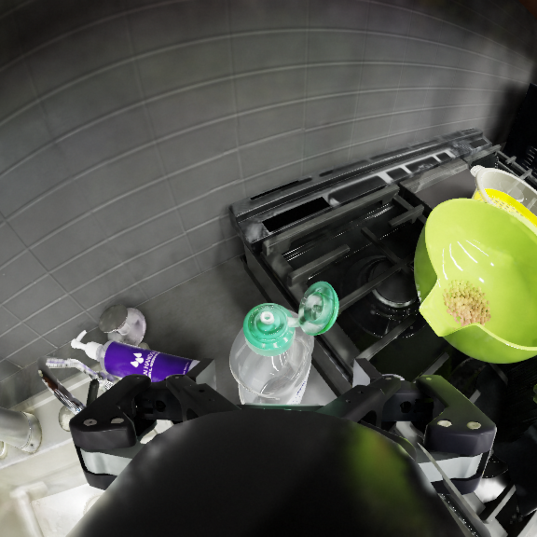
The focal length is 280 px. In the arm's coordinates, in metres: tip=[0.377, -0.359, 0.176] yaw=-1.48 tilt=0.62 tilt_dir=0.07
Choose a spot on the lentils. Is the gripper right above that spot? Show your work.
Lentils: pixel (469, 298)
Where the gripper would land: (286, 408)
Error right in the image ~ 0.215 m
Error up in the image ~ 0.088 m
Image right, in the arm's axes = (cos(yaw), sin(yaw)) = (cos(-1.48), sin(-1.48)) = (0.091, -0.996)
Image up, in the arm's axes = (-sin(yaw), cos(yaw)) = (0.996, 0.091)
Move = error right * image right + error up * image up = 0.215 * (0.091, -0.996) + 0.088 * (0.996, 0.091) = (0.107, -0.206) m
New position = tip + move = (0.377, -0.359) + (0.107, -0.206) = (0.484, -0.565) m
Length of the move = sqrt(0.107**2 + (-0.206)**2) = 0.232 m
Lined up (within 0.02 m)? 0.232 >= 0.02, so no
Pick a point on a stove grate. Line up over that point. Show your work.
Stove grate: pixel (289, 283)
Where the gripper would land: (286, 408)
Error right in the image ~ 0.004 m
Error up in the image ~ 0.125 m
Image right, in the arm's axes = (cos(yaw), sin(yaw)) = (cos(-1.48), sin(-1.48)) = (0.091, -0.996)
Image up, in the arm's axes = (-sin(yaw), cos(yaw)) = (0.996, 0.091)
Move = error right * image right + error up * image up = 0.004 * (0.091, -0.996) + 0.125 * (0.996, 0.091) = (0.125, 0.007) m
New position = tip + move = (0.377, -0.359) + (0.125, 0.007) = (0.502, -0.352) m
Length of the move = sqrt(0.125**2 + 0.007**2) = 0.125 m
Lined up already (within 0.02 m)? 0.125 >= 0.02, so no
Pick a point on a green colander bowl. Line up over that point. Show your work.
Green colander bowl: pixel (509, 262)
Where the gripper would land: (286, 408)
Error right in the image ~ 0.282 m
Error up in the image ~ 0.121 m
Image right, in the arm's axes = (cos(yaw), sin(yaw)) = (cos(-1.48), sin(-1.48)) = (0.091, -0.996)
Image up, in the arm's axes = (-sin(yaw), cos(yaw)) = (0.996, 0.091)
Move = error right * image right + error up * image up = 0.282 * (0.091, -0.996) + 0.121 * (0.996, 0.091) = (0.146, -0.270) m
New position = tip + move = (0.377, -0.359) + (0.146, -0.270) = (0.523, -0.629) m
Length of the move = sqrt(0.146**2 + (-0.270)**2) = 0.307 m
Lined up already (within 0.02 m)? 0.307 >= 0.02, so no
